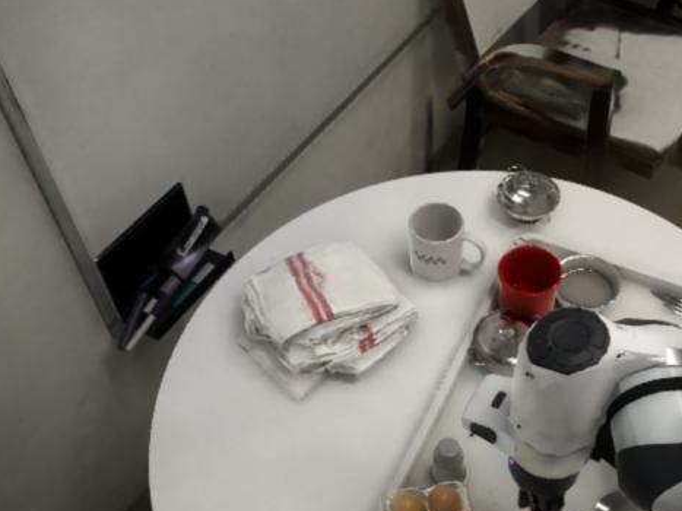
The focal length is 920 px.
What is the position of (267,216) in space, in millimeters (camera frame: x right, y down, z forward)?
(-147, -78, 1877)

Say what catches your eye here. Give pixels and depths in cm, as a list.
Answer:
- white mug [444, 243]: 131.2 cm
- red mug [527, 267]: 133.6 cm
- white folded towel [286, 361]: 127.0 cm

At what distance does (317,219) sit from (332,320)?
27.1 cm

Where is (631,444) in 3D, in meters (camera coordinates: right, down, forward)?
(0.248, 0.161, 0.766)

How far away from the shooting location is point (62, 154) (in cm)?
132.7

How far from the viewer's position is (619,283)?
1.316 m

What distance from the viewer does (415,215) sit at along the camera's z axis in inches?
53.50

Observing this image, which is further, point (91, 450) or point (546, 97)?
point (546, 97)

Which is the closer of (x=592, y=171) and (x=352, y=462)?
(x=352, y=462)

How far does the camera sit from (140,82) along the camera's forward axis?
1.400 m

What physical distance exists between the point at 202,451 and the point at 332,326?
0.240 metres

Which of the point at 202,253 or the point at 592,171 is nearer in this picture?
the point at 202,253

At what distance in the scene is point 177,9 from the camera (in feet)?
4.599

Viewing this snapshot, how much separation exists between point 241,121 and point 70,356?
19.60 inches

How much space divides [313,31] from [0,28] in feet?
2.266

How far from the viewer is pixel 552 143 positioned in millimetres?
2073

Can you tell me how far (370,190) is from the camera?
1522mm

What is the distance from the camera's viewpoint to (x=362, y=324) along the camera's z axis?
4.188 feet
